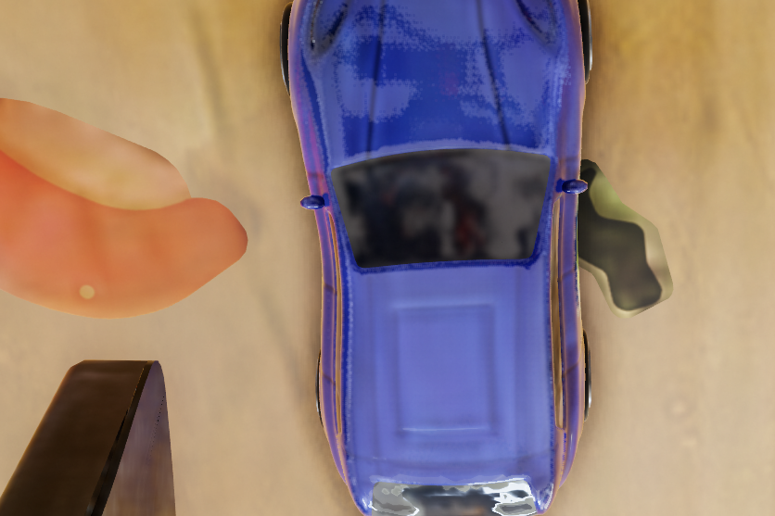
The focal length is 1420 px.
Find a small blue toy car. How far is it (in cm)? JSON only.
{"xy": [459, 113], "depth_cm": 14.7}
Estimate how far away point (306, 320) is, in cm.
17.6
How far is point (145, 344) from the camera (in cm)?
17.7
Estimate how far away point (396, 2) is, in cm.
14.6
